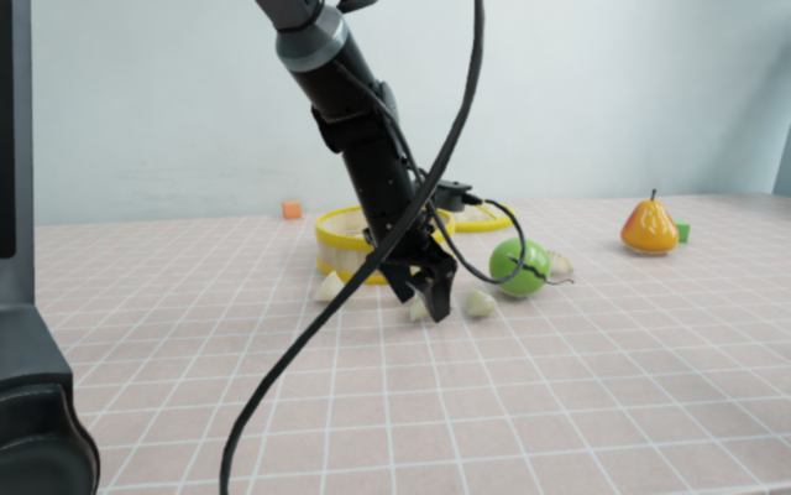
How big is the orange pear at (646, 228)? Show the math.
Actual size: about 8.0 cm
Edges: (634, 208), (660, 253)
Size in pixels = sqrt((660 - 634)^2 + (253 - 208)^2) = 52 px
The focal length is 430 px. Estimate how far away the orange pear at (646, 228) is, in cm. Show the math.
Distance from the camera = focal length * actual size / size in pixels = 430 * 8.0 / 52 = 66.2 cm
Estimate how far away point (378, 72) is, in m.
0.920
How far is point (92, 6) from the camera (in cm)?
82.8
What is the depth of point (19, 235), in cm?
15.2
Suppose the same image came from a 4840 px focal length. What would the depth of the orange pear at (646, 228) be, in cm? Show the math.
Distance from the camera = focal length * actual size / size in pixels = 4840 * 8.0 / 52 = 744.6 cm
